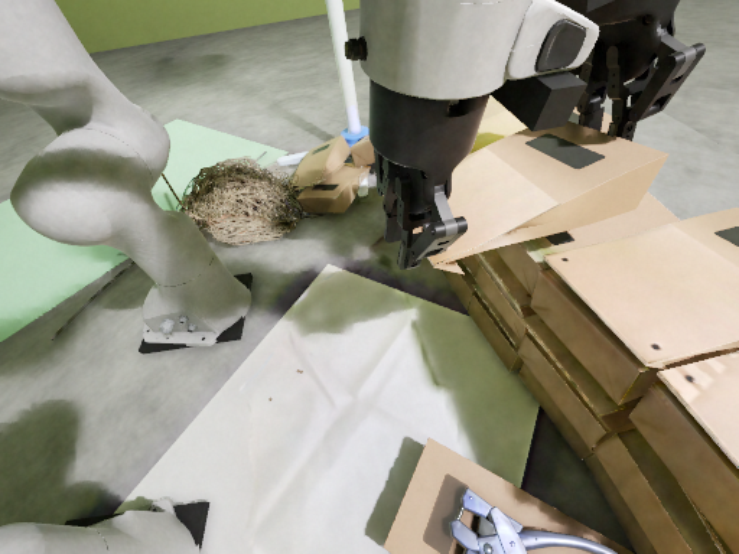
Q1. Where along the depth axis is the silver hand hole puncher located at (505, 534), counting from the camera? Tell me briefly.
A1. About 34.3 cm from the camera.

Q2. Is the distance from the camera to the surface at (259, 349) smaller than the distance from the camera to the surface at (648, 430)?
A2. nope

Q3. What is the true 3D distance from the surface at (185, 476) to the silver hand hole puncher located at (505, 534)? Tell me briefly.
A3. roughly 45.4 cm

Q4. What's the z-distance of the surface at (733, 333) from the camera? Answer in a sentence.
A4. I'd say 25.2 cm.

